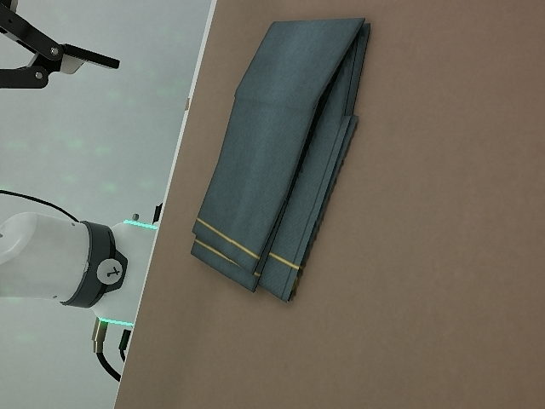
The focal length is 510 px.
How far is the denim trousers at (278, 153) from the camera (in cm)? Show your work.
True size: about 24.8 cm
Opposite edges: (232, 280), (327, 19)
Size in pixels = sqrt((327 - 232)^2 + (280 - 19)^2) = 278 px
Depth = focal length * true size / size in pixels = 510 * 24.8 / 278 = 45.5 cm
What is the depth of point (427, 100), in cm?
36.0
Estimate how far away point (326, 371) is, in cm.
37.2
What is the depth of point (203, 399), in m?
0.478
